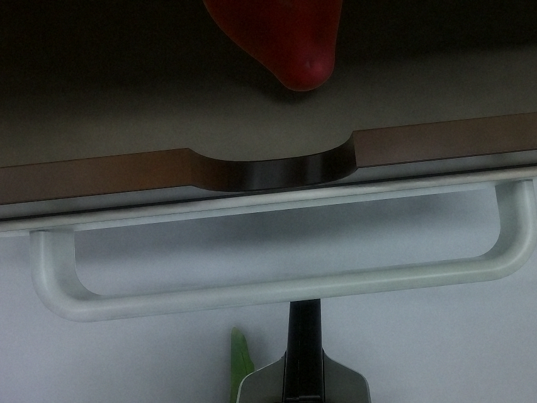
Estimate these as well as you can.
<question>Should the TCP slide left or right to align with the spot at pixel (356, 50)?</question>
<answer>Right.</answer>
<question>Which is closer, the spot at pixel (161, 19) or the spot at pixel (345, 90), to the gripper fingertips?</question>
<answer>The spot at pixel (345, 90).</answer>
<question>I want to know how far the spot at pixel (356, 50) is from the camera. No need to be exact. Spell it out.</question>
<answer>Sixteen centimetres.</answer>
